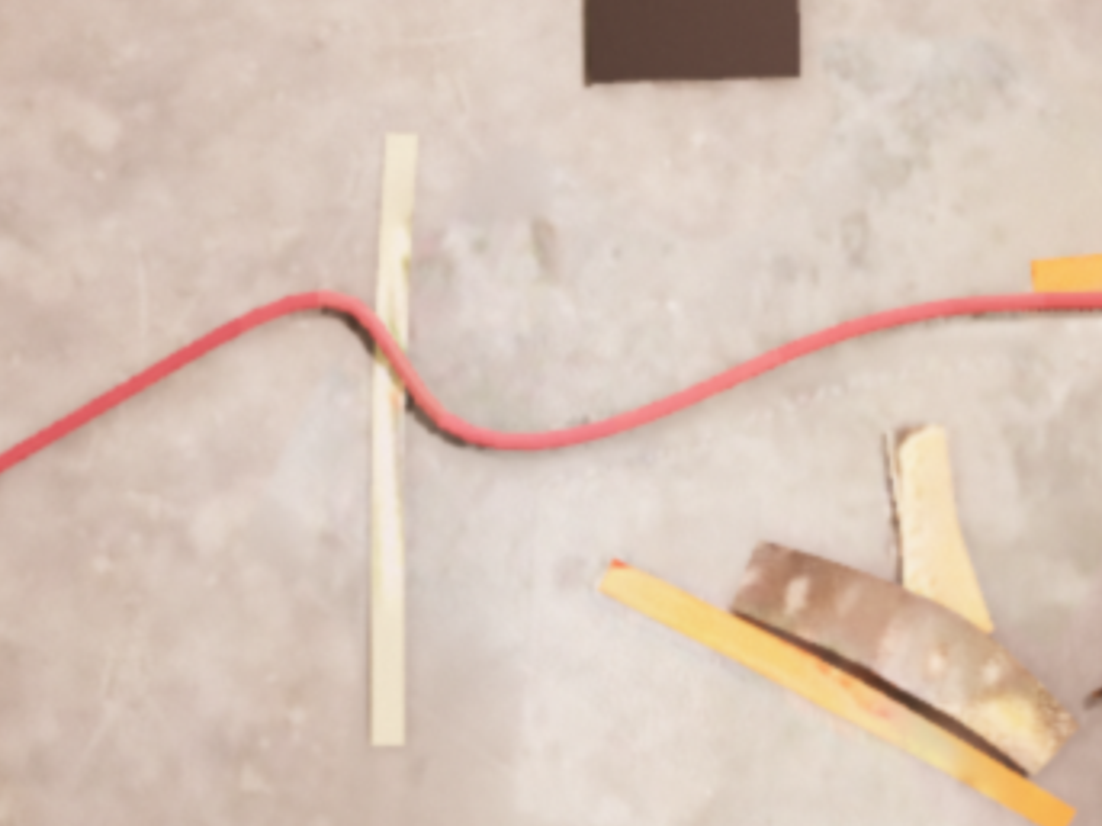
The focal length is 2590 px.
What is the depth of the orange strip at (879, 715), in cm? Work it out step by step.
True span ≈ 30.7 cm
Opposite edges: (607, 570), (1072, 818)
Span in pixels = √((1072 − 607)² + (818 − 570)²) = 527 px
Depth = focal length × true span / span in pixels = 2590 × 30.7 / 527 = 150.9 cm
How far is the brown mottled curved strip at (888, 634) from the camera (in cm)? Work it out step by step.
True span ≈ 21.3 cm
Opposite edges: (750, 559), (1071, 735)
Span in pixels = √((1071 − 750)² + (735 − 559)²) = 366 px
Depth = focal length × true span / span in pixels = 2590 × 21.3 / 366 = 150.7 cm
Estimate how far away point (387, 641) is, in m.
1.554
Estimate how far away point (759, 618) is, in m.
1.534
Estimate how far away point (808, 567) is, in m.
1.534
